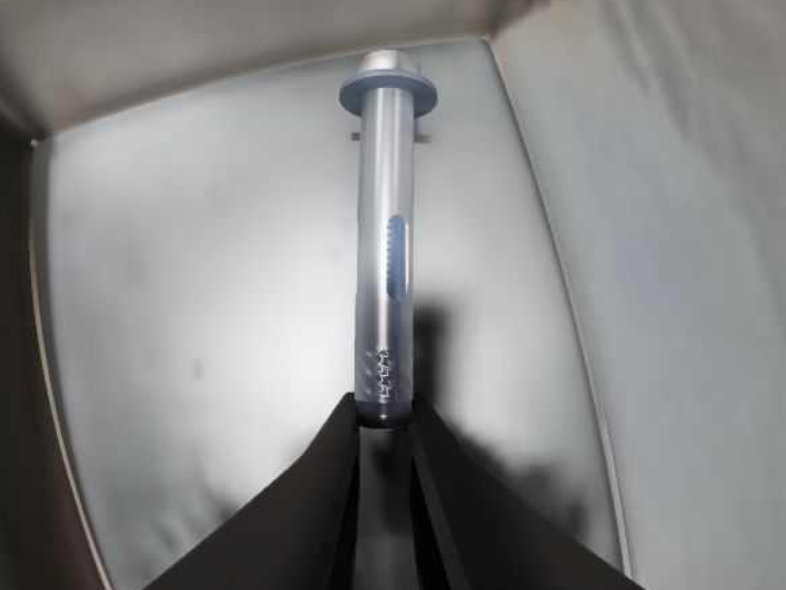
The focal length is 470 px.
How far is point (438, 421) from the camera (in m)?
0.089
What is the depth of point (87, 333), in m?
0.117
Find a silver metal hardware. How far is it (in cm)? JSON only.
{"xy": [421, 89], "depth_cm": 10.5}
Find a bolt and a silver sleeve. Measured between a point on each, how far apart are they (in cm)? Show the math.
Bolt: pixel (365, 414), depth ≈ 9.3 cm
Silver sleeve: pixel (390, 130), depth ≈ 10.2 cm
Gap in the image plane ≈ 6.1 cm
Depth gap = 10.2 - 9.3 = 0.9 cm
Total distance = sqrt(gap in the image plane^2 + depth gap^2) = sqrt(6.1^2 + 0.9^2) = 6.2 cm
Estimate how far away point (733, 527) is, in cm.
7.2
